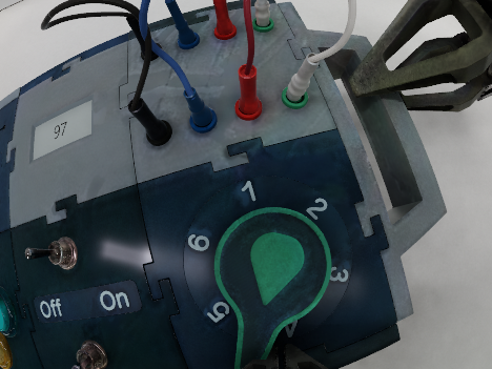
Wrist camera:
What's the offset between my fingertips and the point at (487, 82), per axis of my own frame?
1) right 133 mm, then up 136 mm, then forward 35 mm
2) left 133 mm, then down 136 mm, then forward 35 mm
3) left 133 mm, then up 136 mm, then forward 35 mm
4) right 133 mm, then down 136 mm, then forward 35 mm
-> 1
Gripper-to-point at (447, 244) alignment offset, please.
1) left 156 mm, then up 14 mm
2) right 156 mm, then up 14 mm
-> 2
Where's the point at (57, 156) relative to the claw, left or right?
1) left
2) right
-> 1
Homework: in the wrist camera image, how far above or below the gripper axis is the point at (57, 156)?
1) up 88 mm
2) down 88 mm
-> 1
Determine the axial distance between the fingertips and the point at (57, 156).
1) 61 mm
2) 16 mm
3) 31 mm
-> 3
